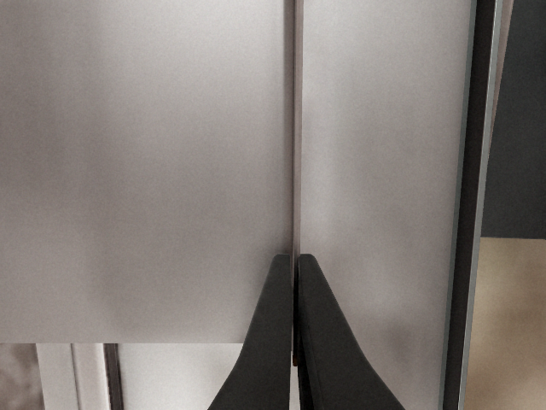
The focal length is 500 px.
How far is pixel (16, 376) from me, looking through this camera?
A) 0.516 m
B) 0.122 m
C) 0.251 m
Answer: C) 0.251 m
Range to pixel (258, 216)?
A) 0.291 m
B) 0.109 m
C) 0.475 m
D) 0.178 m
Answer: B) 0.109 m
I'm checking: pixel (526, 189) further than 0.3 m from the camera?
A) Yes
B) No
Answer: A) Yes
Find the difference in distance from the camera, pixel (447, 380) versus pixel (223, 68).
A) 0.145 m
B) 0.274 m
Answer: A) 0.145 m
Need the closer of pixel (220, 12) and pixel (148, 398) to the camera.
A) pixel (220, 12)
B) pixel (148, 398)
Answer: A) pixel (220, 12)
